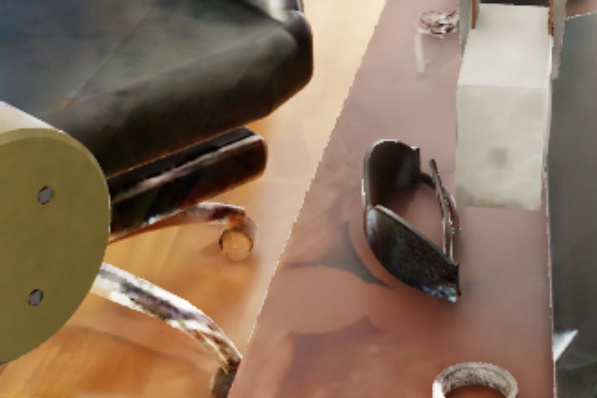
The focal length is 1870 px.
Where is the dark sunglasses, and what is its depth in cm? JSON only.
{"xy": [402, 167], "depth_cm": 117.0}
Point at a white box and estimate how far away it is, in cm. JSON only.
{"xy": [514, 78], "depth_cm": 99.2}
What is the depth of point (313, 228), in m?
1.14
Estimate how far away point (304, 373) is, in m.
1.01
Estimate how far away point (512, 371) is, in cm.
101.4
